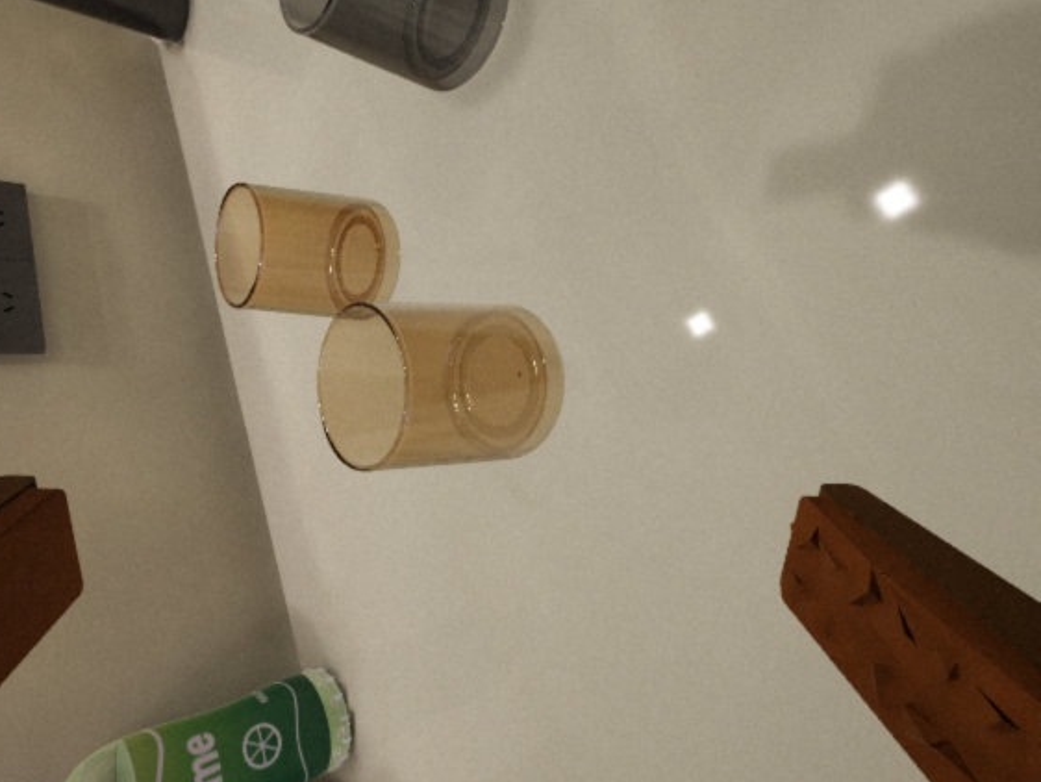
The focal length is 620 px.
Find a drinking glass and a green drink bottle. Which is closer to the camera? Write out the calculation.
Drinking glass: pixel (467, 406), depth: about 24.6 cm
Green drink bottle: pixel (304, 747), depth: about 41.7 cm
Comparison: 24.6 < 41.7
Answer: drinking glass
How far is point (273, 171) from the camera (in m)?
0.52
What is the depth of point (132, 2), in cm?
62.7
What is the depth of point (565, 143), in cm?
28.1
